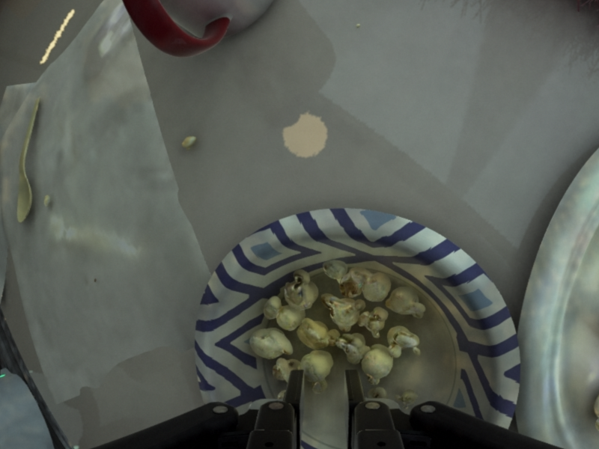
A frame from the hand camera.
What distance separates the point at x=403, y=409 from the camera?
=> ~14.7 cm
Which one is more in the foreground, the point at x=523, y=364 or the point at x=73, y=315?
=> The point at x=523, y=364
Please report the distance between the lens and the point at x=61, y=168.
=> ~26.3 cm
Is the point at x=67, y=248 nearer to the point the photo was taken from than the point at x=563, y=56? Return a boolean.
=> False
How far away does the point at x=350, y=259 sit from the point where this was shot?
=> ~14.9 cm
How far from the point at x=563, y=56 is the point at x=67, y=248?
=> ~37.9 cm
